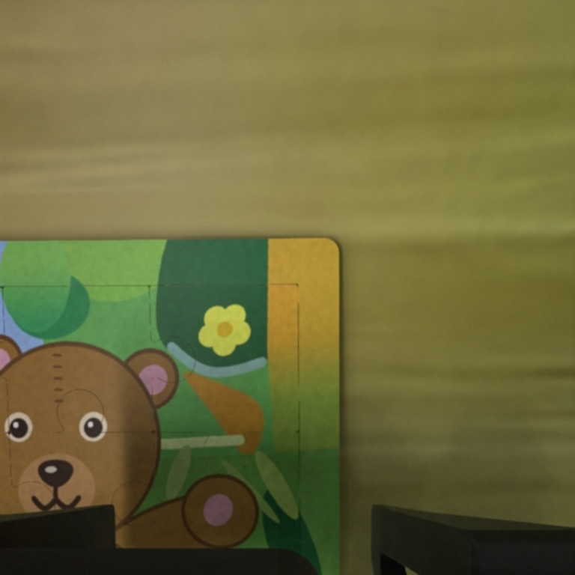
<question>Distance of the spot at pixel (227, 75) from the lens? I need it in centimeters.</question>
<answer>The depth is 17.1 centimeters.</answer>
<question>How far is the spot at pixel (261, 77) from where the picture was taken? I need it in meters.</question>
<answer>Looks like 0.171 meters.</answer>
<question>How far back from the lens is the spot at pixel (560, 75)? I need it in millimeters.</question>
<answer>Around 169 millimeters.</answer>
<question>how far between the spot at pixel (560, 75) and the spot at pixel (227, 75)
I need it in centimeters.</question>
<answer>They're about 9.2 centimeters apart.</answer>
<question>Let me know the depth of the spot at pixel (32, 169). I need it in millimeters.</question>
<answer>Roughly 174 millimeters from the viewpoint.</answer>
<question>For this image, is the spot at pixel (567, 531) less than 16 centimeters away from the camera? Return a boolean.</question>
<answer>true</answer>
